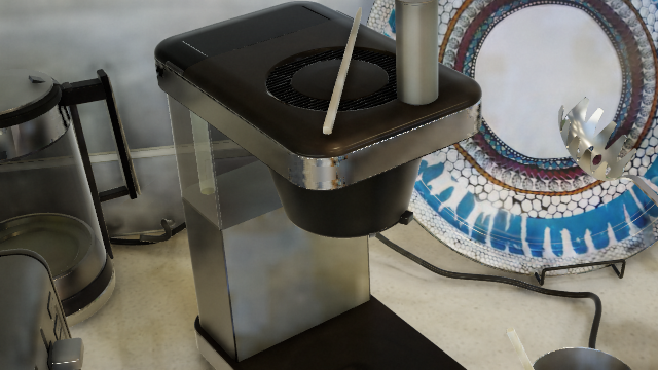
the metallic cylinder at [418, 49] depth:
74.9 cm.
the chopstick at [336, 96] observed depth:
77.0 cm.
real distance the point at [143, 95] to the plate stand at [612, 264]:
57.0 cm.
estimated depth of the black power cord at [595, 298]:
107.1 cm.
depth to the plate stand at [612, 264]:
115.1 cm.
